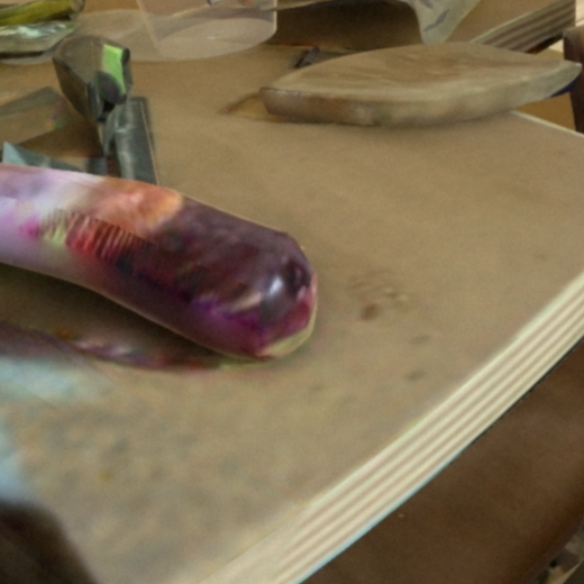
depth from camera for the spot at pixel (302, 491)
Round it. Reply in plain English.
Approximately 0.11 metres.
What distance is the wooden dish at (398, 97) from the camera at? Round it. Reply in plain English.
Roughly 0.19 metres from the viewpoint.
Could you tell me how far apart the wooden dish at (398, 97) and the spot at pixel (302, 491) really are? Round it. Reply in plain English.
Roughly 0.13 metres in a straight line.
How far is the purple rounded cylinder at (227, 272) from where the picture was taken? Round it. Reply in plain English.
About 0.12 metres from the camera.
Estimate depth: the clear plastic beaker at (207, 17). Round it. Reply in plain English.
Roughly 0.25 metres from the viewpoint.
